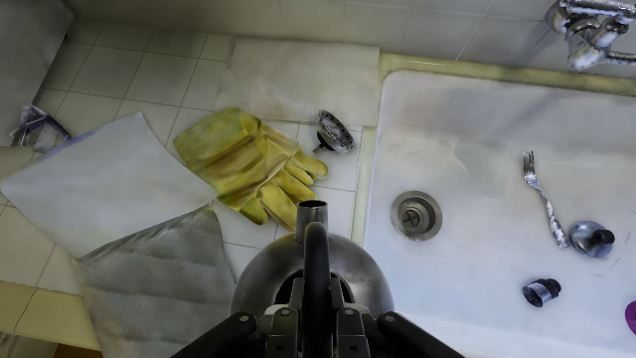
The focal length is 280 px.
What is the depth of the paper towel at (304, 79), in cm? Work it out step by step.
Real span ≈ 29.2 cm
Edge pixels: (221, 73), (378, 86)
Span in pixels = √((378 - 221)² + (86 - 73)²) = 158 px
Depth = focal length × real span / span in pixels = 280 × 29.2 / 158 = 51.7 cm
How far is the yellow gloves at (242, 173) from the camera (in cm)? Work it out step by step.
Real span ≈ 13.9 cm
Edge pixels: (224, 204), (271, 126)
Span in pixels = √((271 - 224)² + (204 - 126)²) = 91 px
Depth = focal length × real span / span in pixels = 280 × 13.9 / 91 = 42.8 cm
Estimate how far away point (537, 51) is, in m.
0.48
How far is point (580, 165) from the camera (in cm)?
63.1
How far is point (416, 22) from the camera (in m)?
0.46
